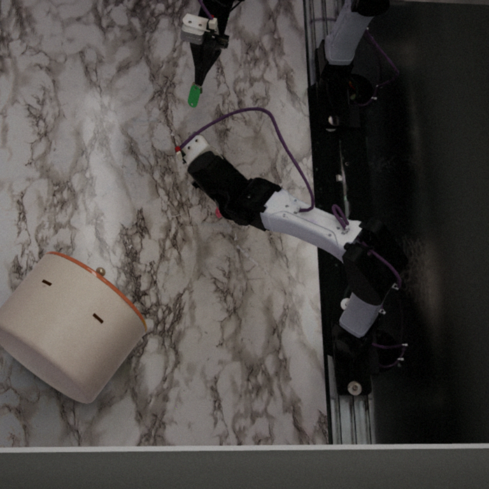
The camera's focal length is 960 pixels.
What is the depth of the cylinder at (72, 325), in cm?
174.9
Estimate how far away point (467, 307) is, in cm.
205.2
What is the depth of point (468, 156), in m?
2.188
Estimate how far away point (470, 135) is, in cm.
220.9
